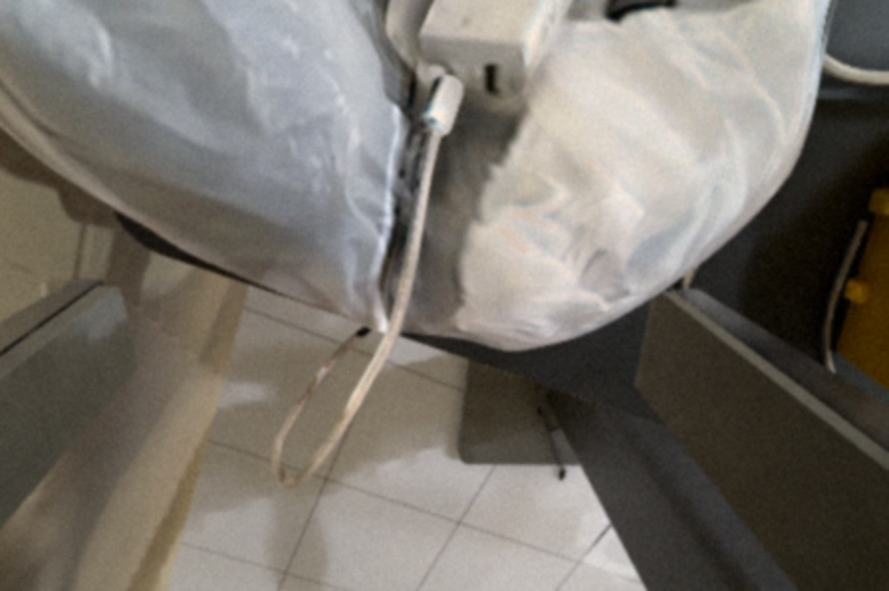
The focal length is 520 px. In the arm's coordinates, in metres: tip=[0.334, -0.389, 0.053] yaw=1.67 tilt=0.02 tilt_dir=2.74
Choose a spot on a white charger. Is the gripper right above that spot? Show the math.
White charger: pixel (477, 20)
Going straight down, the gripper lands at: (384, 228)
Error right in the image: about 0.022 m
Error up in the image: about 0.048 m
Image right, in the arm's axes = (cos(yaw), sin(yaw)) = (cos(1.67), sin(1.67)) = (-0.099, 0.995)
Image up, in the arm's axes = (-sin(yaw), cos(yaw)) = (-0.995, -0.099)
Move = error right * image right + error up * image up = 0.022 * (-0.099, 0.995) + 0.048 * (-0.995, -0.099) = (-0.050, 0.017) m
Goal = tip + move = (0.334, -0.389) + (-0.050, 0.017) = (0.284, -0.372) m
Length of the move = sqrt((-0.050)^2 + 0.017^2) = 0.053 m
Lined up (within 0.02 m)? 0.053 >= 0.02, so no
